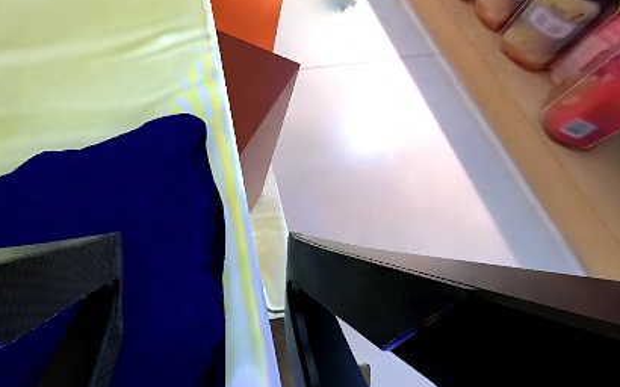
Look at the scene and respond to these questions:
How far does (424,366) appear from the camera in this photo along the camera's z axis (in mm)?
41

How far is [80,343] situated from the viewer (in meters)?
0.063

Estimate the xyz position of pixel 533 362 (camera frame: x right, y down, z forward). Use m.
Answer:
(0.012, 0.010, 0.029)

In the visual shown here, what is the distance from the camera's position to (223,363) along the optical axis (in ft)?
0.324

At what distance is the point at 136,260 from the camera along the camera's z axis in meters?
0.101

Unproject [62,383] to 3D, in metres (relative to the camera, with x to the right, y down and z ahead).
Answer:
(-0.043, 0.032, 0.057)

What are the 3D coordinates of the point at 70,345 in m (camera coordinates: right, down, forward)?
(-0.046, 0.028, 0.062)

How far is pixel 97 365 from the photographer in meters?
0.061

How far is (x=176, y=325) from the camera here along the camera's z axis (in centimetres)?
9.8

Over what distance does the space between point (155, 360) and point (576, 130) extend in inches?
30.11

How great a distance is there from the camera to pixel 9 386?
8.1 centimetres

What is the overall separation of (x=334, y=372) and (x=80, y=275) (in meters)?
0.047

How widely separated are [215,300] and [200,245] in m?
0.016

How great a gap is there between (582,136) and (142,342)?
0.769 metres

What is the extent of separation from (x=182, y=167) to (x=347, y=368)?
0.078m

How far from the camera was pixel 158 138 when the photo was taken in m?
0.119

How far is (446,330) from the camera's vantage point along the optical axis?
0.121ft
